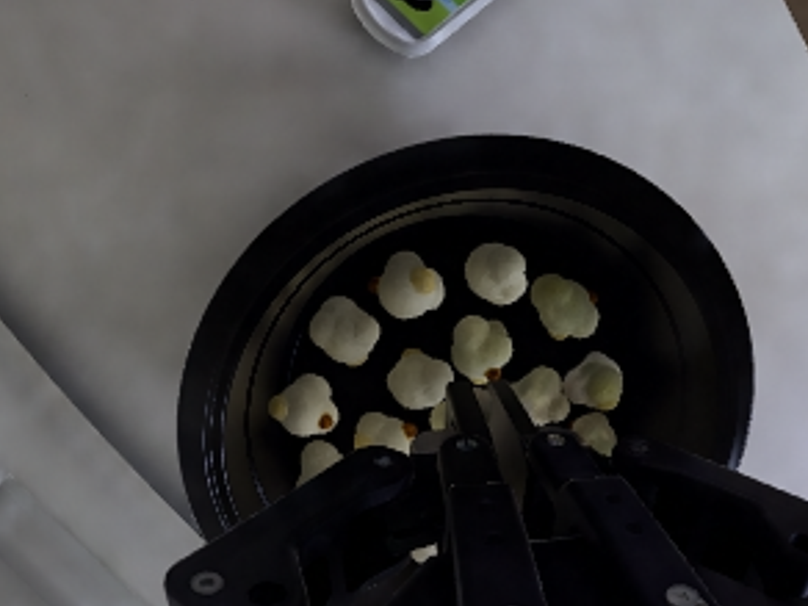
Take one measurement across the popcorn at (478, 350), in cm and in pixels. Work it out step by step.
Actual span ≈ 2.0 cm
Endpoints: (451, 350), (511, 350)
Apparent span = 511 − 451 = 60 px
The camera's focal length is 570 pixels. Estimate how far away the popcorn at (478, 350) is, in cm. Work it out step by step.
Depth = focal length × actual span / apparent span = 570 × 2.0 / 60 = 19.0 cm
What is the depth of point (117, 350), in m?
0.248
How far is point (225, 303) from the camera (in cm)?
14.0
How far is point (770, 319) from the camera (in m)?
0.252
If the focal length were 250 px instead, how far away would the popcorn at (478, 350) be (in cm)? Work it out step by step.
Depth = focal length × actual span / apparent span = 250 × 2.0 / 60 = 8.3 cm
